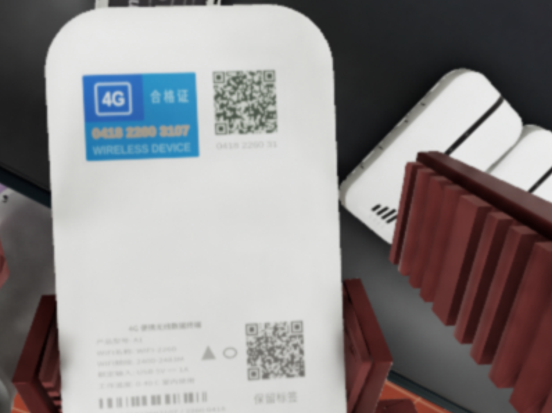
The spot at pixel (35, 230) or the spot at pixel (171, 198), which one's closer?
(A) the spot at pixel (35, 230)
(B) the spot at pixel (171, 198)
B

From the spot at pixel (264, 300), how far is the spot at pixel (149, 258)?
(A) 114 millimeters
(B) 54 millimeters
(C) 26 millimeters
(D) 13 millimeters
C

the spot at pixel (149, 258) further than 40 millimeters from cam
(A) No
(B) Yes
B

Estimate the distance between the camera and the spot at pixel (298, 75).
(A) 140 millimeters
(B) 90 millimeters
B

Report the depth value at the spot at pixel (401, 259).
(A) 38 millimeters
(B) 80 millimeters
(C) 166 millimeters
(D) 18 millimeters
B

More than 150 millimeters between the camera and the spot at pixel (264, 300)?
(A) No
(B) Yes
A

